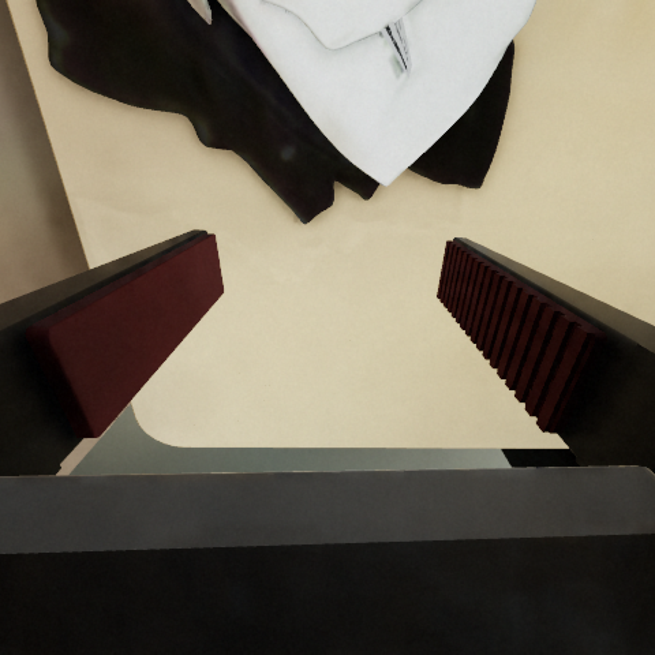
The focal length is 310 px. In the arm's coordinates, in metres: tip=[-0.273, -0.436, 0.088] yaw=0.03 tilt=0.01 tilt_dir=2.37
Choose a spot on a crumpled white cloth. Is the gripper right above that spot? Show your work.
Crumpled white cloth: at (414, 96)
Spot straight below the gripper: (334, 210)
Offset right in the picture: about 0.044 m
Offset up in the picture: about 0.069 m
Picture right, in the arm's axes = (cos(yaw), sin(yaw)) = (cos(0.03), sin(0.03)) = (1.000, 0.030)
Picture up, in the arm's axes = (-sin(yaw), cos(yaw)) = (-0.030, 1.000)
Move = offset right * picture right + offset up * picture up = 0.044 * (1.000, 0.030) + 0.069 * (-0.030, 1.000) = (0.042, 0.070) m
Target = tip + move = (-0.273, -0.436) + (0.042, 0.070) = (-0.231, -0.366) m
Distance to move = sqrt(0.042^2 + 0.070^2) = 0.082 m
Lined up (within 0.02 m)? 0.082 >= 0.02, so no
